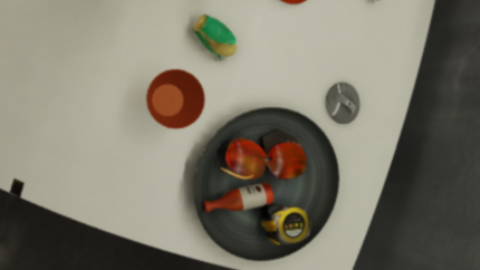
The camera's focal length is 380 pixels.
What's the distance from my viewpoint to the tape measure near (274, 217) in cm? A rough figure will do.
57 cm
How wide is the tape measure near (274, 217) from the gripper's point of view in cm? A rough figure will do.
8 cm
